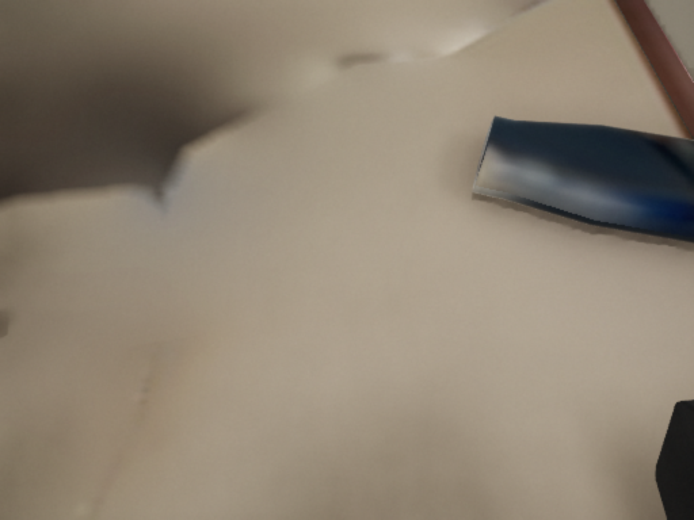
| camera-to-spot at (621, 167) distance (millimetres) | 147 |
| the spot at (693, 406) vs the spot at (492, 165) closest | spot at (693, 406) |
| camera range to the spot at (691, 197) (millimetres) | 143 |
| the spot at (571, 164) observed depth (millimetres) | 148 |
